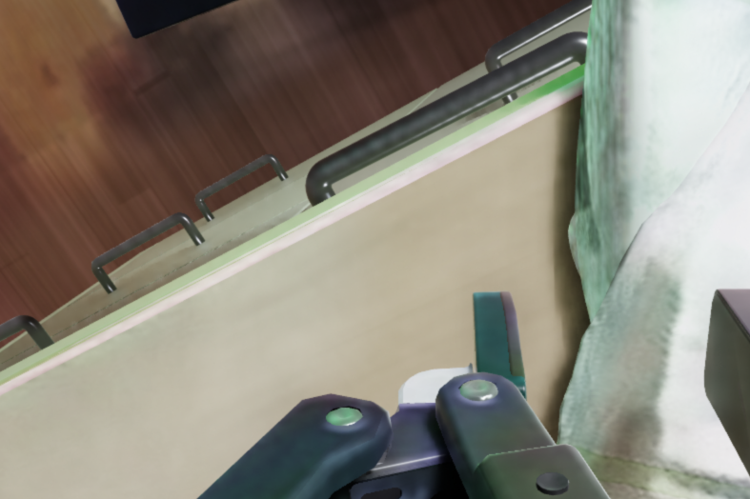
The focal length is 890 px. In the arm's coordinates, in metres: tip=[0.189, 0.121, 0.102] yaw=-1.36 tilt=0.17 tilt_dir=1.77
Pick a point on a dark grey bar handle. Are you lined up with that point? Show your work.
Dark grey bar handle: at (544, 56)
Spot straight below the gripper: (608, 299)
Offset right in the picture ≈ -0.022 m
Offset up in the picture ≈ 0.033 m
Picture right, in the arm's axes = (cos(yaw), sin(yaw)) = (cos(-1.36), sin(-1.36)) = (0.209, -0.978)
Picture up, in the arm's axes = (-sin(yaw), cos(yaw)) = (0.978, 0.209)
Move = offset right * picture right + offset up * picture up = -0.022 * (0.209, -0.978) + 0.033 * (0.978, 0.209) = (0.028, 0.028) m
New position = tip + move = (0.189, 0.121) + (0.028, 0.028) = (0.217, 0.149) m
Distance to move = sqrt(0.028^2 + 0.028^2) = 0.040 m
Lined up (within 0.02 m)? 0.040 >= 0.02, so no
